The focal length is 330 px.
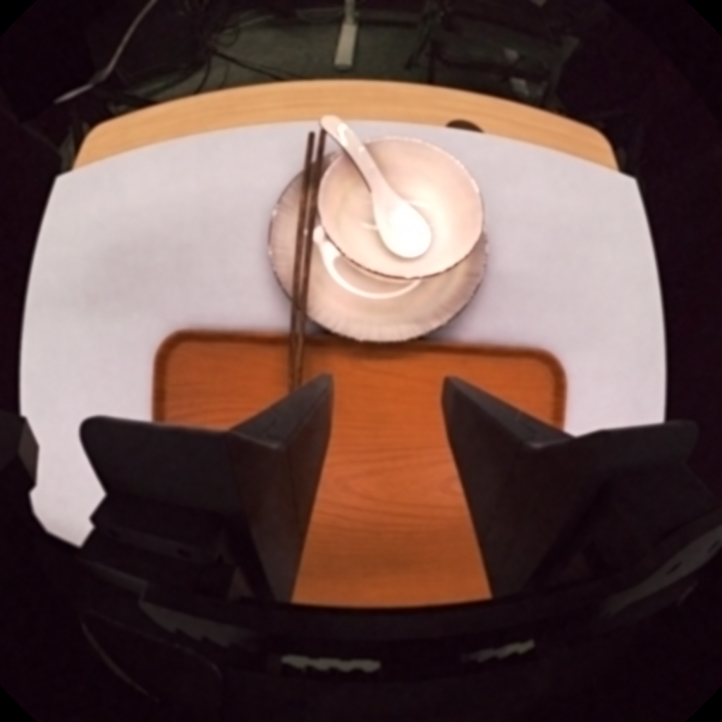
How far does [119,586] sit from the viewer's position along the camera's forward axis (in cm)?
3.6

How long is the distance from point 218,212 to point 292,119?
5.98 inches

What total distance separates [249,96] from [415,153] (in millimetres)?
267

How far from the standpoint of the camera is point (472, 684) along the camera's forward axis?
1.4 centimetres

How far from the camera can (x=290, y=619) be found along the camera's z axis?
2.7cm

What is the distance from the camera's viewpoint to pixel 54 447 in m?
0.264

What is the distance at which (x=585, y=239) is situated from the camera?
286mm

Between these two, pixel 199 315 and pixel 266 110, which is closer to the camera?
pixel 199 315

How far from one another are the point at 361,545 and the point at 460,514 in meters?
0.092

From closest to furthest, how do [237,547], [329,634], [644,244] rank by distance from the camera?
[329,634]
[237,547]
[644,244]

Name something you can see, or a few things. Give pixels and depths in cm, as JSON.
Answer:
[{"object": "brown wooden chopstick", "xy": [290, 386], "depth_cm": 23.8}, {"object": "white ceramic spoon", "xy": [408, 229], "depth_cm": 26.2}]

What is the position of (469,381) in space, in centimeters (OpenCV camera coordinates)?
(9.2, 1.7, 27.3)

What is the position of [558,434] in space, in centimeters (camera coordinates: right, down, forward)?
(4.3, 1.6, 6.3)

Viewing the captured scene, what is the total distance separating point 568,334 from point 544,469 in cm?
28.6

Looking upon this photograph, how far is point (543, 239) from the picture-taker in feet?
0.934

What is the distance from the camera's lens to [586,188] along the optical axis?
29.0cm

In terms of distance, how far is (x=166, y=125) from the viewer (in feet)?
1.012
